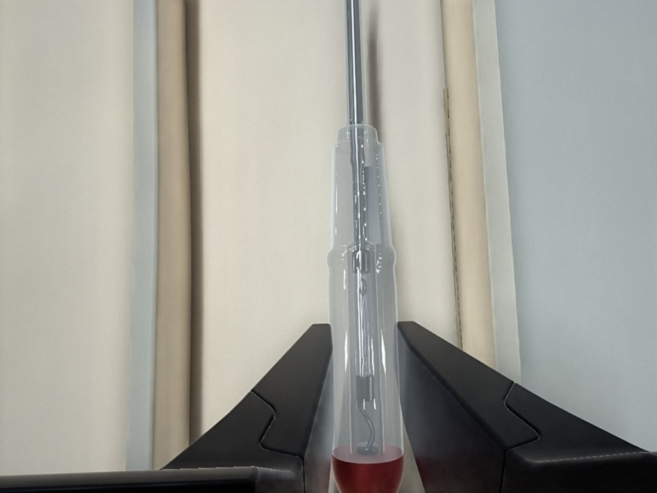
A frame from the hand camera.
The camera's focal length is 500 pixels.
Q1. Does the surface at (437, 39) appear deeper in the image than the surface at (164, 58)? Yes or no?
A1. yes

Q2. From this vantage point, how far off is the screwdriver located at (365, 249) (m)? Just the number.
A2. 0.102

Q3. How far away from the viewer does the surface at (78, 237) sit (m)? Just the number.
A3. 0.143

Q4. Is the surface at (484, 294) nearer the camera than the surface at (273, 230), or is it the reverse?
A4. surface at (484, 294)

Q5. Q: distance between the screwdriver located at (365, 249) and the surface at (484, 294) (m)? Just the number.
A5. 0.038

